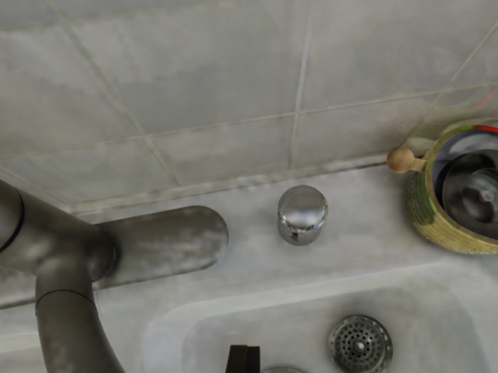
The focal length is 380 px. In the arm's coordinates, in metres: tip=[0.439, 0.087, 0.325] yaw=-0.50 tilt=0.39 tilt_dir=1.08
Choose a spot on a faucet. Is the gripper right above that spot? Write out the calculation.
Faucet: pixel (42, 235)
Going straight down, the gripper lands at: (256, 333)
Gap right in the picture ~ -0.129 m
Gap up in the picture ~ 0.069 m
Picture right, in the arm's axes = (cos(yaw), sin(yaw)) = (cos(-0.50), sin(-0.50)) = (0.878, -0.479)
Picture up, in the arm's axes = (-sin(yaw), cos(yaw)) = (0.479, 0.878)
Move = gap right * picture right + gap up * picture up = -0.129 * (0.878, -0.479) + 0.069 * (0.479, 0.878) = (-0.080, 0.122) m
Target = tip + move = (0.439, 0.087) + (-0.080, 0.122) = (0.359, 0.209) m
Length of the move = sqrt((-0.080)**2 + 0.122**2) = 0.146 m
Lined up (within 0.02 m)? 0.146 >= 0.02, so no
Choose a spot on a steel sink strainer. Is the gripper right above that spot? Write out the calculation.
Steel sink strainer: pixel (352, 343)
Going straight down, the gripper lands at: (256, 333)
Gap right in the picture ~ 0.131 m
Gap up in the picture ~ -0.013 m
Picture right, in the arm's axes = (cos(yaw), sin(yaw)) = (cos(-0.50), sin(-0.50)) = (0.878, -0.479)
Picture up, in the arm's axes = (-sin(yaw), cos(yaw)) = (0.479, 0.878)
Move = gap right * picture right + gap up * picture up = 0.131 * (0.878, -0.479) + (-0.013) * (0.479, 0.878) = (0.109, -0.074) m
Target = tip + move = (0.439, 0.087) + (0.109, -0.074) = (0.548, 0.013) m
Length of the move = sqrt(0.109**2 + (-0.074)**2) = 0.132 m
Lined up (within 0.02 m)? 0.132 >= 0.02, so no
